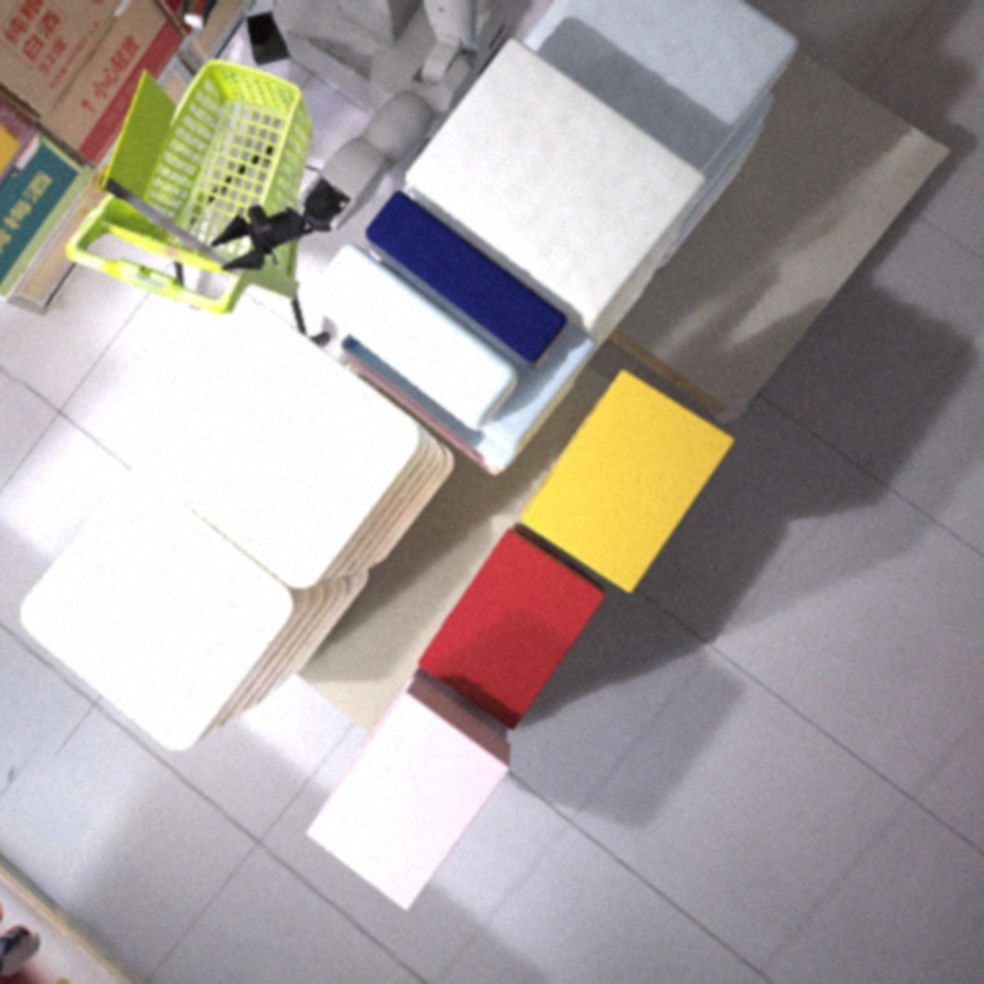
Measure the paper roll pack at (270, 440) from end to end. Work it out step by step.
Real size ≈ 40.7 cm
Endpoints: (190, 379), (374, 520)
Size in pixels = sqrt((374 - 190)^2 + (520 - 379)^2) = 232 px
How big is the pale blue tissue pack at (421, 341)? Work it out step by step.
Real size ≈ 36.6 cm
Endpoints: (325, 267), (502, 404)
Size in pixels = sqrt((502 - 325)^2 + (404 - 267)^2) = 224 px
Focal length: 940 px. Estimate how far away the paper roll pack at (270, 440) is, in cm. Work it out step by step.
Distance = focal length * real size / size in pixels = 940 * 40.7 / 232 = 164.9 cm
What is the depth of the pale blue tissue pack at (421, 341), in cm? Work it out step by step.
Distance = focal length * real size / size in pixels = 940 * 36.6 / 224 = 153.6 cm
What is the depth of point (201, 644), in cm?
163.9
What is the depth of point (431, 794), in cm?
158.2
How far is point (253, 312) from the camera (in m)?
1.63
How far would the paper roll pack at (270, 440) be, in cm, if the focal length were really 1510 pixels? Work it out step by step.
Distance = focal length * real size / size in pixels = 1510 * 40.7 / 232 = 264.9 cm
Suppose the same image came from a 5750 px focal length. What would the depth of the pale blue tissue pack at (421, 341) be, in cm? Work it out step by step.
Distance = focal length * real size / size in pixels = 5750 * 36.6 / 224 = 939.5 cm
